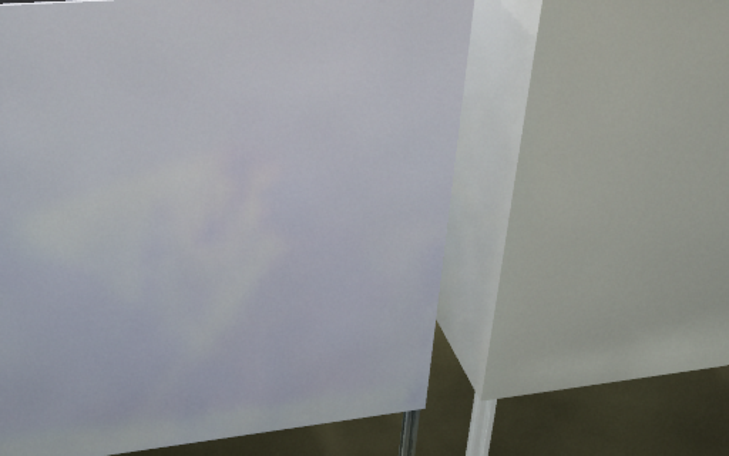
point-to-point distance the spot at pixel (413, 449)–the spot at pixel (413, 431) (cm):
6
the spot at pixel (413, 449) depth estimate (cm):
266
depth reading for the spot at pixel (410, 433) (cm):
264
